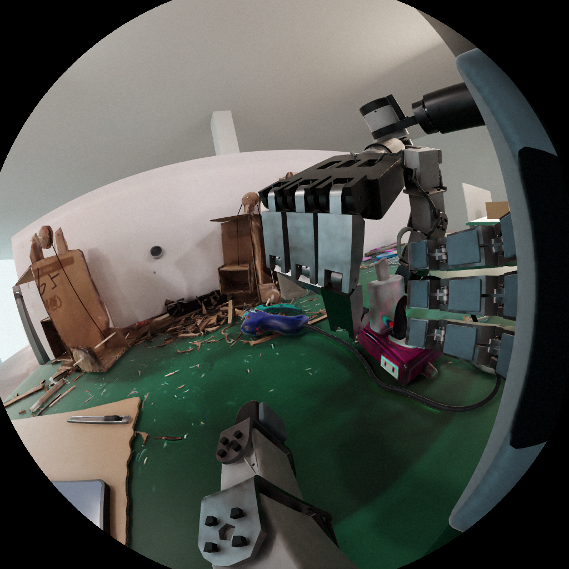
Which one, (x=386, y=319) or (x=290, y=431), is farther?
(x=386, y=319)

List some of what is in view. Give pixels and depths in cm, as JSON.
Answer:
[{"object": "blue glue gun", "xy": [260, 319], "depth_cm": 33.1}, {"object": "brown cardboard model", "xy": [63, 299], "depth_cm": 27.3}]

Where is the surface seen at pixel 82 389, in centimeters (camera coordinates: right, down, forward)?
(-37.2, 19.4, 22.4)

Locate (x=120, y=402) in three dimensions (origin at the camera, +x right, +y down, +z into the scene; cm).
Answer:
(-22.1, 15.9, 19.1)

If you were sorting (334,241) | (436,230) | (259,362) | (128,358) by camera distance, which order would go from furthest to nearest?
1. (128,358)
2. (259,362)
3. (436,230)
4. (334,241)

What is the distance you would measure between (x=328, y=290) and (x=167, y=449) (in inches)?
8.21

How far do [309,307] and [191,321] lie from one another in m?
0.303

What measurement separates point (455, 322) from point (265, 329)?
0.265m

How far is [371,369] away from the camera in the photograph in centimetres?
19.9

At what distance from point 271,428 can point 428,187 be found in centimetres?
23.5

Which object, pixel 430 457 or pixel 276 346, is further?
pixel 276 346

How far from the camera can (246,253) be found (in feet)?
1.825

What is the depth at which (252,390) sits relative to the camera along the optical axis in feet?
0.692

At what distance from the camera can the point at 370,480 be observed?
86 mm

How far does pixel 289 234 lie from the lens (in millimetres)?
169

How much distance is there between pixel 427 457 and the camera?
3.31 inches

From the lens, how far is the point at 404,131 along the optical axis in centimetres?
25.7

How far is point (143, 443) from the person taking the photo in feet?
0.446
